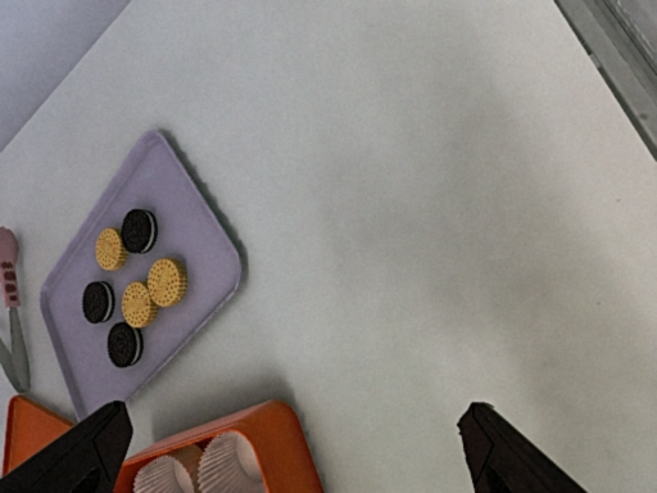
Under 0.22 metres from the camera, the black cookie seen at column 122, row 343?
Nope

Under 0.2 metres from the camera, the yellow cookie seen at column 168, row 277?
Nope

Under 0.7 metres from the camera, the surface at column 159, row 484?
Yep

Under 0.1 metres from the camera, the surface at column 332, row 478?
Nope

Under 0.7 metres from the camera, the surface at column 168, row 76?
Yep

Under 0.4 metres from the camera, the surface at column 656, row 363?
Yep

